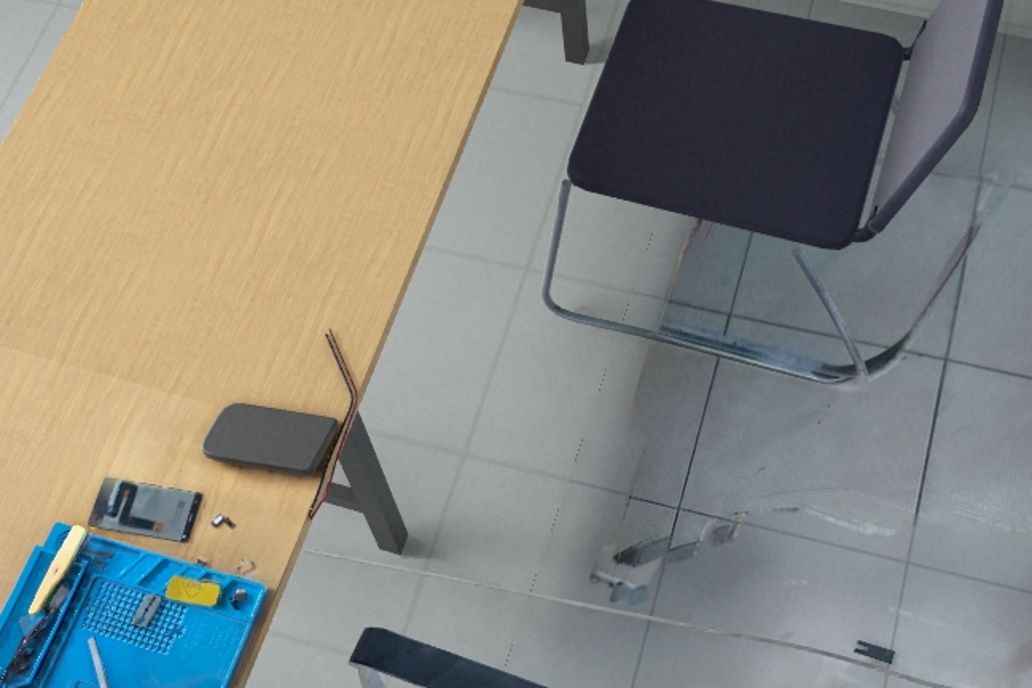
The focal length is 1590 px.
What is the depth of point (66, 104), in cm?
237.1
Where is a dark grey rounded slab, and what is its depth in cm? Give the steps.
Position in the image: (276, 438)
Edges: (210, 428), (326, 447)
Span in pixels = √((326 - 210)² + (447 - 428)²) = 118 px
Actual span ≈ 15.7 cm
Distance from the camera = focal length · actual span / span in pixels = 1590 · 15.7 / 118 = 211.6 cm
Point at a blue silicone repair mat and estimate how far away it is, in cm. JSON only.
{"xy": [160, 655], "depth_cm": 192.4}
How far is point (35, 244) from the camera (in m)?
2.247
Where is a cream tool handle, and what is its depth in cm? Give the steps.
Position in the image: (59, 569)
Edges: (33, 614), (81, 526)
Span in pixels = √((81 - 33)² + (614 - 526)²) = 100 px
Actual span ≈ 11.9 cm
Distance from the camera = focal length · actual span / span in pixels = 1590 · 11.9 / 100 = 189.2 cm
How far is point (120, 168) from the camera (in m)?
2.303
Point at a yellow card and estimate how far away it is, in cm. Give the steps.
Position in the image: (187, 586)
Edges: (167, 587), (217, 597)
Span in pixels = √((217 - 167)² + (597 - 587)²) = 51 px
Actual span ≈ 6.5 cm
Distance from the camera = focal length · actual span / span in pixels = 1590 · 6.5 / 51 = 202.6 cm
